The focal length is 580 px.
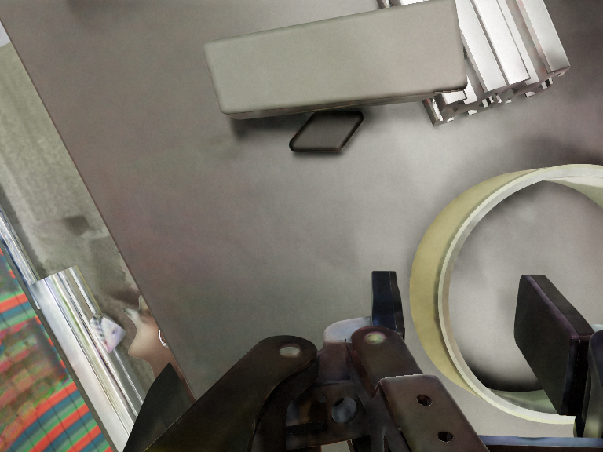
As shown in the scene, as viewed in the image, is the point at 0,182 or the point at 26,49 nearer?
the point at 26,49

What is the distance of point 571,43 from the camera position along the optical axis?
0.186 m

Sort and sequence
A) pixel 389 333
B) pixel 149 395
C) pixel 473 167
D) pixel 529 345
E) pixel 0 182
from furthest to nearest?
pixel 0 182 → pixel 149 395 → pixel 473 167 → pixel 529 345 → pixel 389 333

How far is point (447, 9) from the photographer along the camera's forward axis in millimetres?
164

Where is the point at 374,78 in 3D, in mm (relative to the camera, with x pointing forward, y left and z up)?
(168, -21, 43)

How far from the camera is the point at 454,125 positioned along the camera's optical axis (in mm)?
192

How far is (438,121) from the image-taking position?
0.610 ft

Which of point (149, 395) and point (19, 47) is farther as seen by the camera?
point (149, 395)

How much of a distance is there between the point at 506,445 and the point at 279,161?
126mm

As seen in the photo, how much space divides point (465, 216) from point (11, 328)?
33.57 inches

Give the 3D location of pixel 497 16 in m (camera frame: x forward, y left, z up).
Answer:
(0.168, -0.058, 0.062)

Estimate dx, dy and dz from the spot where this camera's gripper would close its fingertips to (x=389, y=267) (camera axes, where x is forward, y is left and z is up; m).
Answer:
(0.029, 0.015, 0.008)

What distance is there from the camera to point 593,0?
184mm

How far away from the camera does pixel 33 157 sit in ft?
3.498

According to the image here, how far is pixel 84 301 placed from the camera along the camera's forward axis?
3.442 feet

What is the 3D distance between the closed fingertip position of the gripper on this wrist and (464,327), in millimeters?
35

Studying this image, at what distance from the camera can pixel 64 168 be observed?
1065 mm

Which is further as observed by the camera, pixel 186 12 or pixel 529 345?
pixel 186 12

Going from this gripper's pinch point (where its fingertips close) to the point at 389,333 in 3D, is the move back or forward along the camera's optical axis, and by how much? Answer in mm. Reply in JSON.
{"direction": "back", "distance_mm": 44}

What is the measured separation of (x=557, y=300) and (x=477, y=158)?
2.50 inches

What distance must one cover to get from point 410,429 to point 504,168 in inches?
4.98

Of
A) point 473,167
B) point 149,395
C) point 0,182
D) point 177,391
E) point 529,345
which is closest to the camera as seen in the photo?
point 529,345

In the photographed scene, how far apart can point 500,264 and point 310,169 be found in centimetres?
7.3

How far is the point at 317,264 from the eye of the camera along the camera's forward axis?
0.201 metres

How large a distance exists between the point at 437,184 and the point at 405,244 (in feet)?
0.076

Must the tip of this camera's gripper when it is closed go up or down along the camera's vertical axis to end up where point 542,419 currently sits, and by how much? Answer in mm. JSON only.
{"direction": "down", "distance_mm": 38}

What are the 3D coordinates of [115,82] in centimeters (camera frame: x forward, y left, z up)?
(19.8, 6.2, 4.8)
